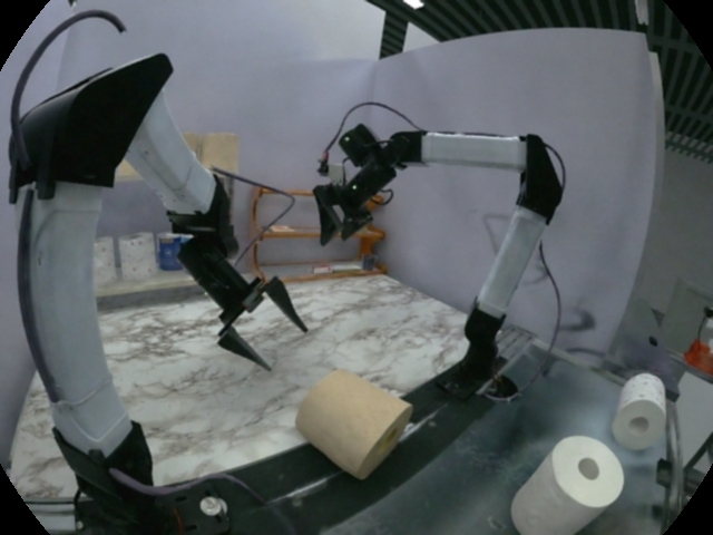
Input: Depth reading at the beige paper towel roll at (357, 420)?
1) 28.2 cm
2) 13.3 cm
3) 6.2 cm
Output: 1
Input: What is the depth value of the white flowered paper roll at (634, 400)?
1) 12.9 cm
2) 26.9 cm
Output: 2
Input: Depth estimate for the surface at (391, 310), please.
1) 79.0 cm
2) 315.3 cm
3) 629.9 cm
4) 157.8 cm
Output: 1
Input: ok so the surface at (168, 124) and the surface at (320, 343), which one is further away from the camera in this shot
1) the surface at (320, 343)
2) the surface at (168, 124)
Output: 1
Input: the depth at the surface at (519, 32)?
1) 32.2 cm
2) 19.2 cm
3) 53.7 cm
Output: 3
